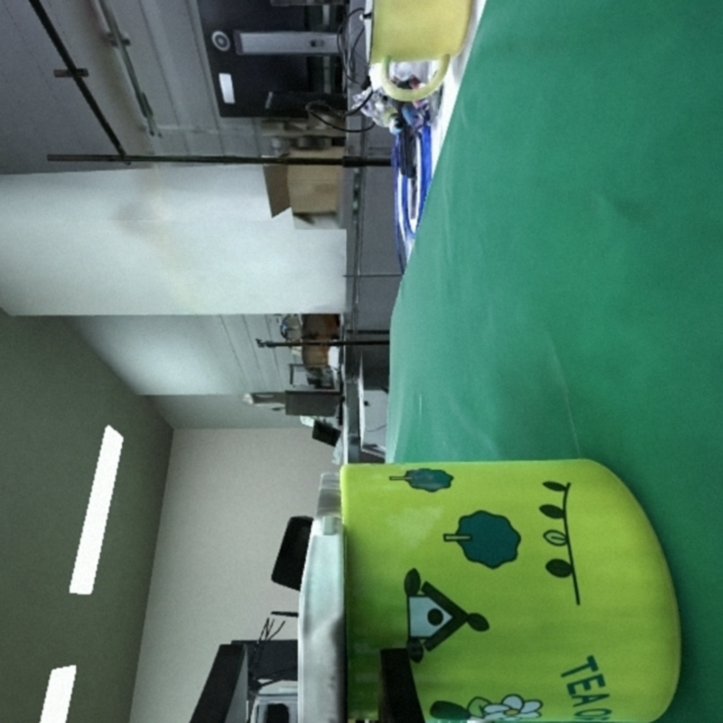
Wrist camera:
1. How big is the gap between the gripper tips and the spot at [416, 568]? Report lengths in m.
About 0.041m
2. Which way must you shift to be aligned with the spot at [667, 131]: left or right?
Right
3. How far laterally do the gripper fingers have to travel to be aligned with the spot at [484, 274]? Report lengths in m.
0.102m to the right
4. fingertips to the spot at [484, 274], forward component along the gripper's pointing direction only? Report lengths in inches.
About 7.0in
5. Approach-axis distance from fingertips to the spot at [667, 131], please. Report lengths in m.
About 0.010m
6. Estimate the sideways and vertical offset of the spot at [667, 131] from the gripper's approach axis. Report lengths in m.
0.100m to the right and 0.147m up
